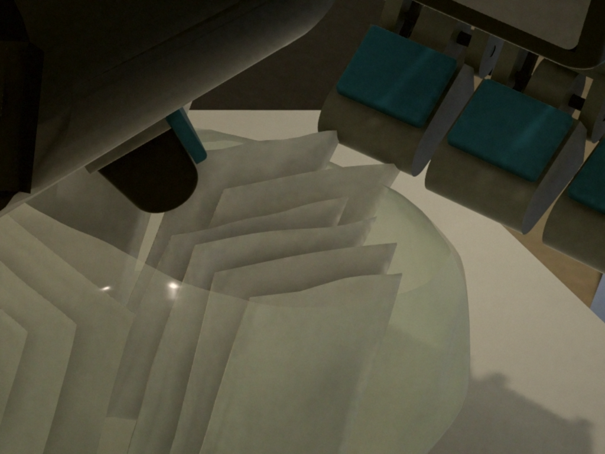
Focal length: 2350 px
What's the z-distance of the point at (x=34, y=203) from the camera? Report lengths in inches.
20.0 inches
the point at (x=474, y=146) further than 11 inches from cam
yes
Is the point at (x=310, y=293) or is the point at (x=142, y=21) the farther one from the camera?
the point at (x=310, y=293)
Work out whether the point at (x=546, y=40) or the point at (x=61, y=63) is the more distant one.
the point at (x=546, y=40)
